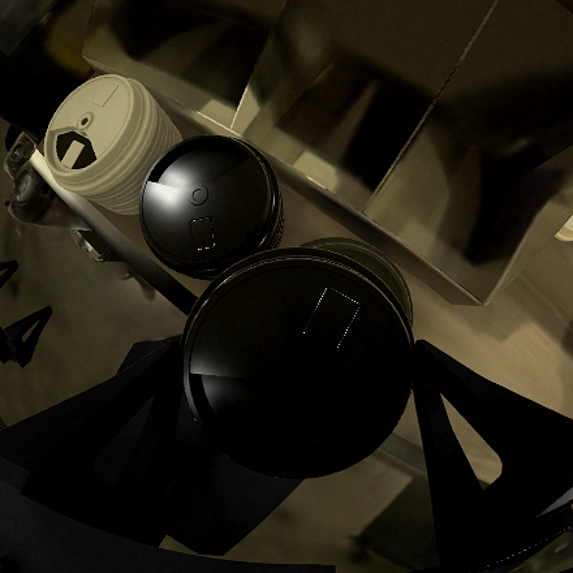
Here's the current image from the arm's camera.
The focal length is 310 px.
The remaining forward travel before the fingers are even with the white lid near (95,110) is eleven centimetres.
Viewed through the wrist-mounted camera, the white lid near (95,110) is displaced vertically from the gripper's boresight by nine centimetres up.
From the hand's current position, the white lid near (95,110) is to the left.
